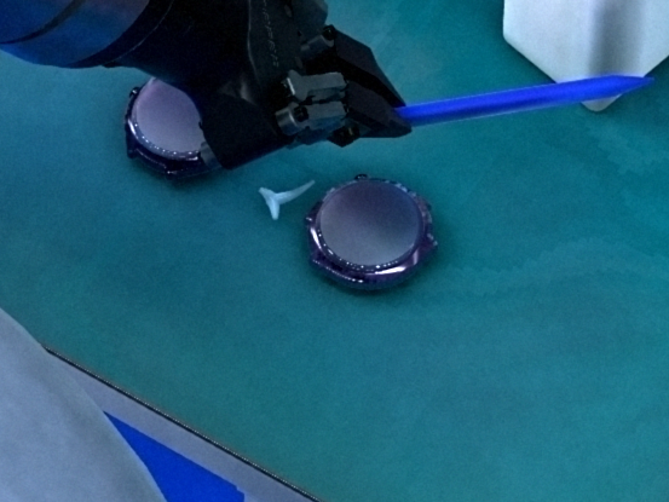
Seen from the camera, point column 243, row 7 lies at a depth of 85.6 cm.
In this photo, of point column 230, row 9 and point column 11, row 220, the more distant one is point column 11, row 220.
Looking through the camera, the white dispenser bottle @ column 574, row 22 is about 101.3 cm away.
From the lens, the dark watch @ column 370, row 229 is about 100.9 cm away.
Measured from the camera, point column 91, row 195 is 103.9 cm away.
